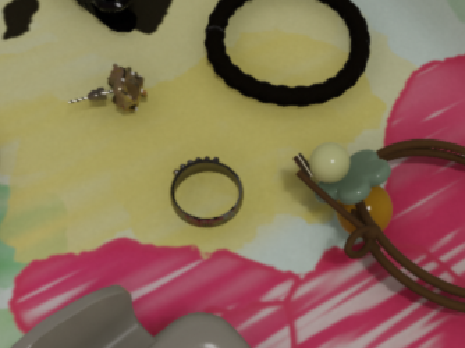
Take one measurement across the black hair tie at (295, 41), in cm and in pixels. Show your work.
Real size ~ 5.5 cm
Opposite edges: (207, 24), (368, 56)
Apparent size = sqrt((368 - 207)**2 + (56 - 24)**2) = 164 px
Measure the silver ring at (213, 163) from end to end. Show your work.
Real size ~ 2.1 cm
Opposite edges: (169, 192), (243, 192)
Apparent size = 243 - 169 = 74 px
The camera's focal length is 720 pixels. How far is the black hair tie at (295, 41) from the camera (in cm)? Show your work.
Distance from the camera = focal length * real size / apparent size = 720 * 5.5 / 164 = 24.1 cm
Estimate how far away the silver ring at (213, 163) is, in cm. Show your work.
Distance from the camera = focal length * real size / apparent size = 720 * 2.1 / 74 = 20.4 cm
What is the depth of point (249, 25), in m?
0.250
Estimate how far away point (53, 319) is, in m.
0.133
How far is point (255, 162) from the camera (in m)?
0.221
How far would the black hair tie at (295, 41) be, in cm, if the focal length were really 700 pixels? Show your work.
Distance from the camera = focal length * real size / apparent size = 700 * 5.5 / 164 = 23.5 cm
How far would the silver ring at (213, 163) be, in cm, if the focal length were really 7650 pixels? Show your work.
Distance from the camera = focal length * real size / apparent size = 7650 * 2.1 / 74 = 217.1 cm
